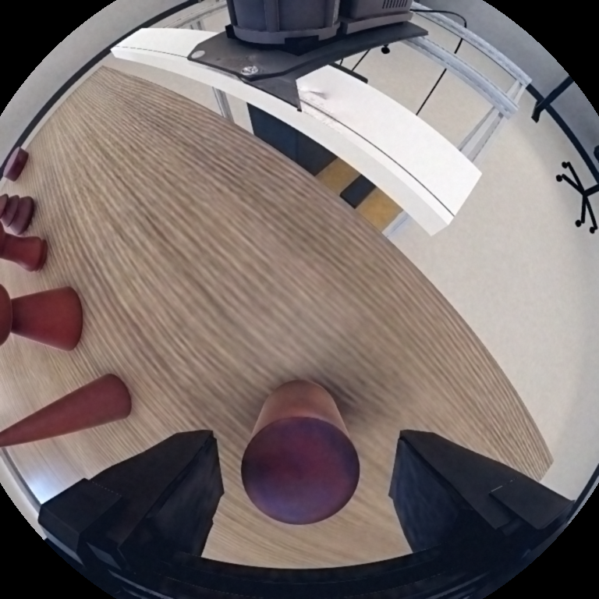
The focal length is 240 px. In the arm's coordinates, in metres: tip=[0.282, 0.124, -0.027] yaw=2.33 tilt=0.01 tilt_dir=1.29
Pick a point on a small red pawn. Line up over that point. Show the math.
Small red pawn: at (33, 257)
Spot straight below the gripper: (304, 421)
Offset right in the image ~ -0.175 m
Offset up in the image ~ 0.080 m
Image right, in the arm's axes = (cos(yaw), sin(yaw)) = (cos(2.33), sin(2.33)) = (-0.688, 0.725)
Image up, in the arm's axes = (-sin(yaw), cos(yaw)) = (-0.725, -0.688)
Move = offset right * image right + offset up * image up = -0.175 * (-0.688, 0.725) + 0.080 * (-0.725, -0.688) = (0.062, -0.182) m
Goal = tip + move = (0.282, 0.124) + (0.062, -0.182) = (0.344, -0.058) m
Distance to move = sqrt(0.062**2 + (-0.182)**2) = 0.192 m
Lined up before the move (within 0.02 m)? 0.192 >= 0.02, so no
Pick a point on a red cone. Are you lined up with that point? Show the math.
Red cone: at (103, 396)
Spot straight below the gripper: (304, 421)
Offset right in the image ~ -0.089 m
Offset up in the image ~ 0.008 m
Image right, in the arm's axes = (cos(yaw), sin(yaw)) = (cos(2.33), sin(2.33)) = (-0.688, 0.725)
Image up, in the arm's axes = (-sin(yaw), cos(yaw)) = (-0.725, -0.688)
Move = offset right * image right + offset up * image up = -0.089 * (-0.688, 0.725) + 0.008 * (-0.725, -0.688) = (0.055, -0.070) m
Goal = tip + move = (0.282, 0.124) + (0.055, -0.070) = (0.337, 0.054) m
Distance to move = sqrt(0.055**2 + (-0.070)**2) = 0.089 m
Lined up (within 0.02 m)? 0.089 >= 0.02, so no
